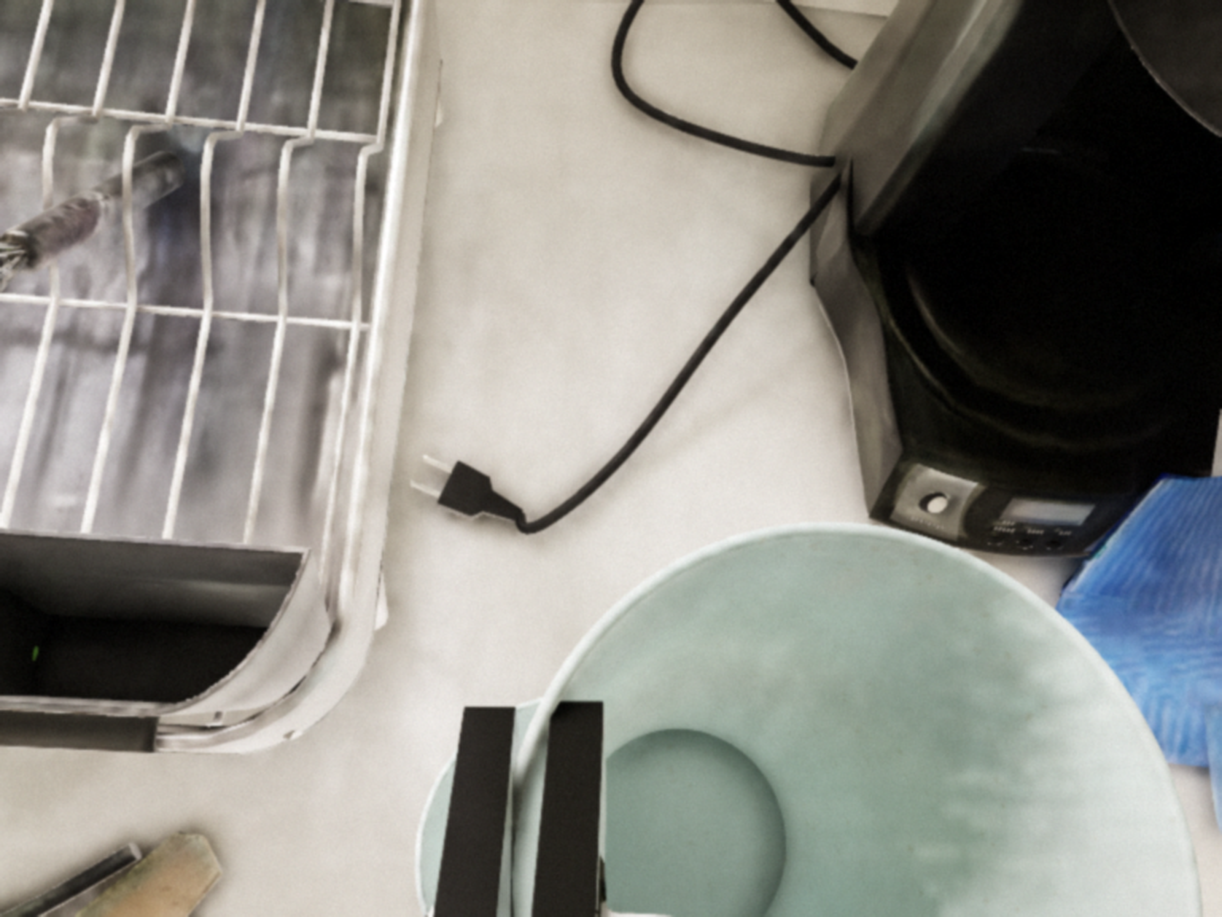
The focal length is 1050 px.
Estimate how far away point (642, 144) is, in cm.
53.9
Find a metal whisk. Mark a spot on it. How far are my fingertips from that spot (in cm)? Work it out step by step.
Where the fingertips would meet: at (536, 768), depth ≈ 13.9 cm
Metal whisk: at (59, 233), depth ≈ 38.4 cm
Forward = object depth − fingertip depth = 38.4 − 13.9 = 24.5 cm
Right of the fingertips ≈ -19.2 cm
Down from the fingertips ≈ -12.3 cm
Total distance = √(forward² + right² + down²) = √(24.5² + (-19.2)² + (-12.3)²) = 33.5 cm
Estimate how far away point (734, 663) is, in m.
0.20
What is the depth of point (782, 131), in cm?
55.0
